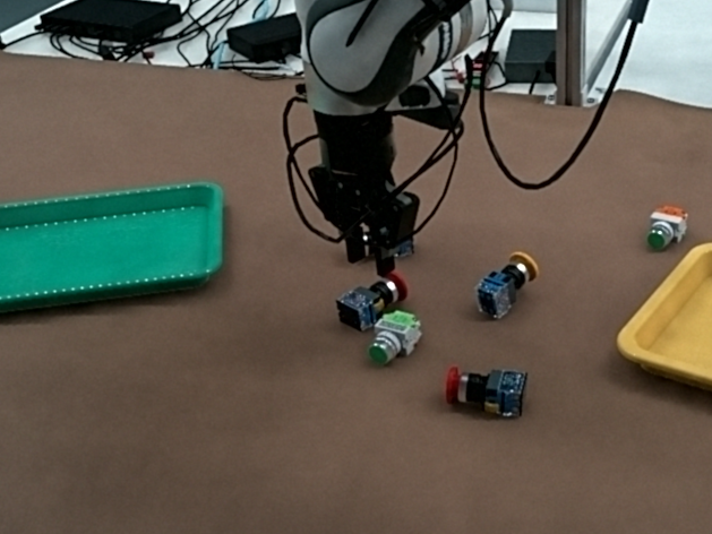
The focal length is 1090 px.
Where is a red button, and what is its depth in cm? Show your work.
Position in the image: (498, 385)
Opposite edges: (446, 387), (526, 393)
Span in the image = sqrt((526 - 446)^2 + (393 - 387)^2) = 80 px
Physical span: about 7.9 cm
Distance = focal length * physical span / span in the image = 1090 * 7.9 / 80 = 107.6 cm
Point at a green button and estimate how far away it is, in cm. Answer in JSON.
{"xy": [402, 330], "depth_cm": 115.8}
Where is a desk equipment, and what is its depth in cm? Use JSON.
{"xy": [136, 26], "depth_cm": 203.9}
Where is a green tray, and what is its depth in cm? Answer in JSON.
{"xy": [82, 240], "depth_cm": 139.5}
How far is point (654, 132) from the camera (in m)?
1.646
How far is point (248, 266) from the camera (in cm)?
133.8
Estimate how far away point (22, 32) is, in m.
2.127
